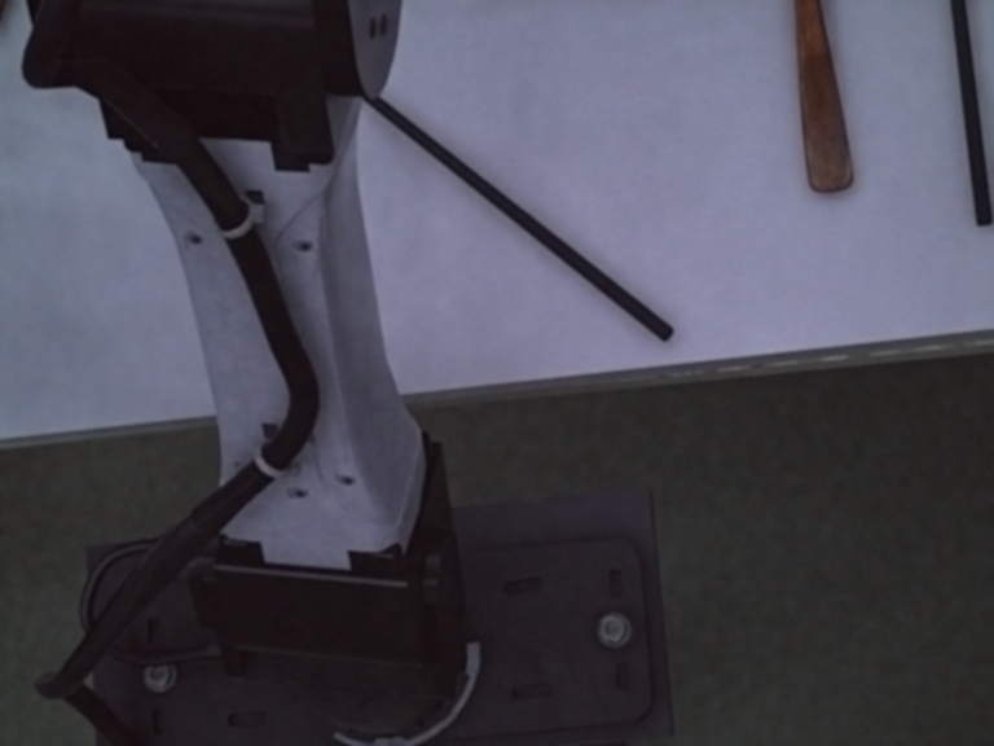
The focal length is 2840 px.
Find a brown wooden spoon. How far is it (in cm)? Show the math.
Pixel: (835, 146)
Opposite edges: (799, 98), (839, 93)
Size in pixels = √((839 − 799)² + (98 − 93)²) = 40 px
True size ≈ 1.5 cm
Distance from the camera = focal length × true size ÷ size in pixels = 2840 × 1.5 ÷ 40 = 106.5 cm
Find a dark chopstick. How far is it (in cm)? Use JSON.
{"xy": [979, 191], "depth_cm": 108.0}
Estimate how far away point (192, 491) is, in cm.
178.0
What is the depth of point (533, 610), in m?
1.07
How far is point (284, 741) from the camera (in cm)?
107.8
